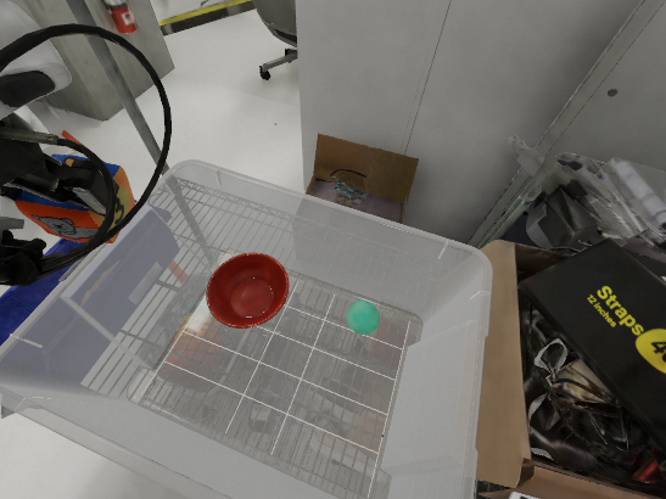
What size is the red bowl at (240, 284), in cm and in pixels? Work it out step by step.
Actual size: about 15.9 cm
Edge pixels: (217, 320), (277, 260)
Size in the image = sqrt((277 - 217)^2 + (320 - 260)^2) = 85 px
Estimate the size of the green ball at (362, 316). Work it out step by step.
Actual size: about 6.3 cm
Edge pixels: (362, 300), (362, 334)
Size in the image = 334 - 300 = 34 px
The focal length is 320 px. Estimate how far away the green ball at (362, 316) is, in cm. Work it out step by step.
Depth = focal length * actual size / size in the image = 320 * 6.3 / 34 = 59.3 cm
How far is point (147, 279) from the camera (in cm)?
52.9
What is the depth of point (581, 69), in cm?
88.7
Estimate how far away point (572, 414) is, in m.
0.460
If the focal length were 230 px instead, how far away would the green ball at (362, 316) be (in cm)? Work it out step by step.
Depth = focal length * actual size / size in the image = 230 * 6.3 / 34 = 42.6 cm
